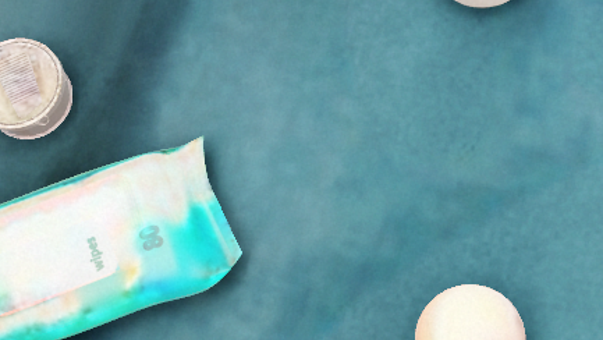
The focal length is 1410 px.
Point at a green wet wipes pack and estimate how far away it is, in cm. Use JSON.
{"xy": [20, 275], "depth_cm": 83.7}
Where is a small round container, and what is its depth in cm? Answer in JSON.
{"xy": [64, 103], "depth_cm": 89.8}
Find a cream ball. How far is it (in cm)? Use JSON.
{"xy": [468, 333], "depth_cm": 78.4}
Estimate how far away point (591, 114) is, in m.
0.885
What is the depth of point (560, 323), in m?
0.845
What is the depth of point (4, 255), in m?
0.841
